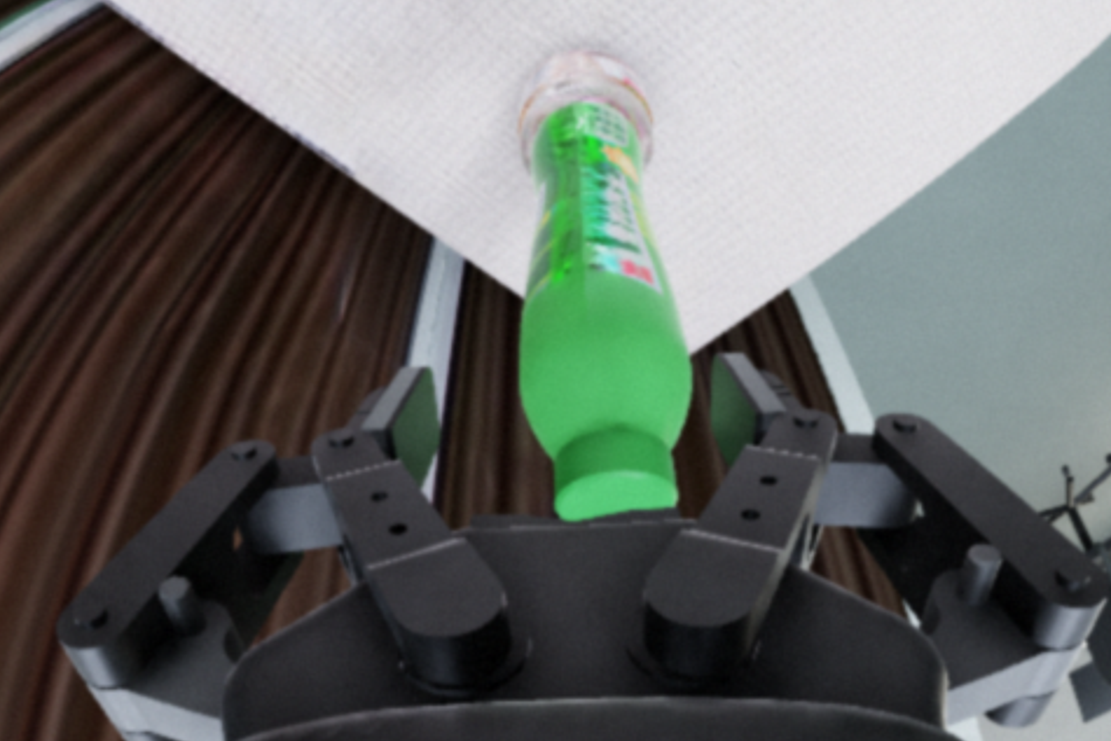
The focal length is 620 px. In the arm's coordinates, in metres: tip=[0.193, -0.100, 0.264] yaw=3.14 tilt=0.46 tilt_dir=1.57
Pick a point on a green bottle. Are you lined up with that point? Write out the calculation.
Green bottle: at (623, 337)
Going straight down, the gripper lands at: (561, 27)
Error right in the picture ≈ 0.017 m
Error up in the picture ≈ -0.028 m
Picture right, in the arm's axes = (cos(yaw), sin(yaw)) = (cos(3.14), sin(3.14)) = (-1.000, 0.002)
Picture up, in the arm's axes = (-sin(yaw), cos(yaw)) = (-0.002, -1.000)
Move = error right · picture right + error up · picture up = 0.017 · (-1.000, 0.002) + (-0.028) · (-0.002, -1.000) = (-0.017, 0.028) m
Target = tip + move = (0.193, -0.100) + (-0.017, 0.028) = (0.176, -0.072) m
Distance to move = √((-0.017)² + 0.028²) = 0.033 m
Lined up (within 0.02 m)? 0.033 ≥ 0.02, so no
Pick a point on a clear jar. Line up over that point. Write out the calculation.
Clear jar: at (571, 68)
Going straight down, the gripper lands at: (561, 27)
Error right in the picture ≈ 0.005 m
Error up in the picture ≈ -0.015 m
Picture right, in the arm's axes = (cos(yaw), sin(yaw)) = (cos(3.14), sin(3.14)) = (-1.000, 0.002)
Picture up, in the arm's axes = (-sin(yaw), cos(yaw)) = (-0.002, -1.000)
Move = error right · picture right + error up · picture up = 0.005 · (-1.000, 0.002) + (-0.015) · (-0.002, -1.000) = (-0.005, 0.015) m
Target = tip + move = (0.193, -0.100) + (-0.005, 0.015) = (0.188, -0.085) m
Distance to move = √((-0.005)² + 0.015²) = 0.016 m
Already lined up (within 0.02 m)? 0.016 < 0.02, so yes
